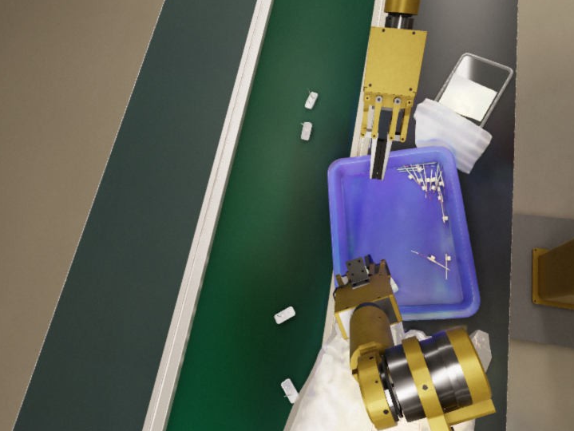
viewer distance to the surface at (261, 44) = 1003 mm
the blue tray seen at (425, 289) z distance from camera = 713 mm
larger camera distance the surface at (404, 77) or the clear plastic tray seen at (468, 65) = the clear plastic tray seen at (468, 65)
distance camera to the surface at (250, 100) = 973 mm
